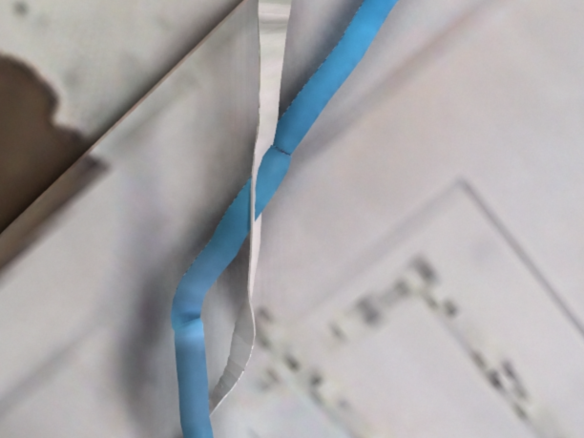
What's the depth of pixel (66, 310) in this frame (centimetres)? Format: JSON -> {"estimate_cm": 16.8}
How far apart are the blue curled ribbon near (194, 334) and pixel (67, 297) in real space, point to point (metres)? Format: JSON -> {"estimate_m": 0.028}
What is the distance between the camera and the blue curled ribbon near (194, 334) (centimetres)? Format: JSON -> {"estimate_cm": 16.1}
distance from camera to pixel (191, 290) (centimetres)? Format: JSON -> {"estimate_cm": 16.1}
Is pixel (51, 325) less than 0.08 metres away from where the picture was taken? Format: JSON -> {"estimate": false}
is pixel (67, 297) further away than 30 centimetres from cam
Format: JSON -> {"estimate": false}
